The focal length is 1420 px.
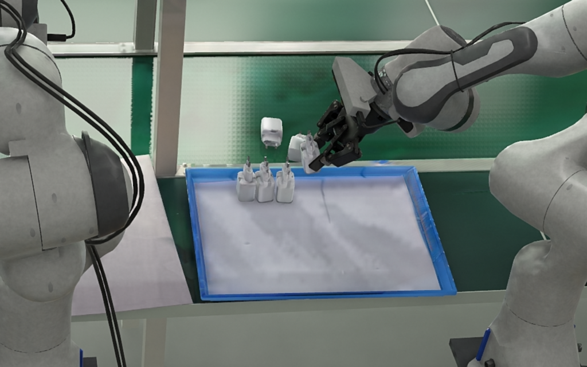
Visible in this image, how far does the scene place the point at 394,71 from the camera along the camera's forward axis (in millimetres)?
2448

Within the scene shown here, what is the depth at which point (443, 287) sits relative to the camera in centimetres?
240.4

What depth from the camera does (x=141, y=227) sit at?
8.065 ft

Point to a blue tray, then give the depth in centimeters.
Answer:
[424,220], 253.8 centimeters

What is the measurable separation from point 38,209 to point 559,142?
84.2cm

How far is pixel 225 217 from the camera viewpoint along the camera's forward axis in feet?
8.205

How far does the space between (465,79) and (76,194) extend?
0.914m

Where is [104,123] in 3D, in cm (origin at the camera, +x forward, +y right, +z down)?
(158.2, -21.1, -6.7)

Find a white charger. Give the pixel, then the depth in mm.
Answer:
(313, 151), 2540 mm

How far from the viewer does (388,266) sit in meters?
2.437

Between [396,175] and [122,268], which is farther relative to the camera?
[396,175]

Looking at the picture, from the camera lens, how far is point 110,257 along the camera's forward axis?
2385 mm

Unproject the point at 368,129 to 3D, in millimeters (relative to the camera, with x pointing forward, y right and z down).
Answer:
(2496, 131, -95)

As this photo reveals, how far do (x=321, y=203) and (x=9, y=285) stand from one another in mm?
991

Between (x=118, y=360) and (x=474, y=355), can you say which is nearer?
(x=118, y=360)

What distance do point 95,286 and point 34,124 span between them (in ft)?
2.601

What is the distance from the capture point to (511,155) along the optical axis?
208.2 cm

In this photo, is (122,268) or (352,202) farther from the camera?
(352,202)

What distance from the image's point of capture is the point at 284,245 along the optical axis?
8.050ft
